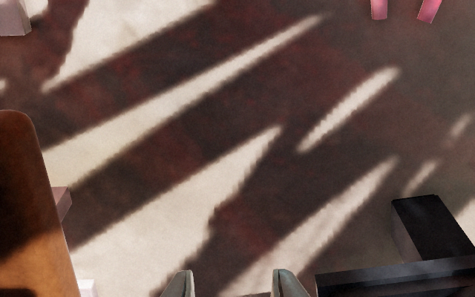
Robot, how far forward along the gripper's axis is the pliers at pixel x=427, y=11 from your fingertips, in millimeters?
250 mm
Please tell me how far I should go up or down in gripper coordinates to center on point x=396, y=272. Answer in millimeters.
Down: 142 mm
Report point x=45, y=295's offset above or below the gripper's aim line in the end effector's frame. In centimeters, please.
Down: 3.0 cm
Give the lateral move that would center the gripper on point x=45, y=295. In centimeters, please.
Left: 5.8 cm
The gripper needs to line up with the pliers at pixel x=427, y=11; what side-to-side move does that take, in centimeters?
Right: 14.5 cm
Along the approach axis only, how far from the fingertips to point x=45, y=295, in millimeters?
31 mm
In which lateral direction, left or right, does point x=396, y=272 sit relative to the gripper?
Right
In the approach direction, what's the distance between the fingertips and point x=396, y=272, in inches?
6.1 in
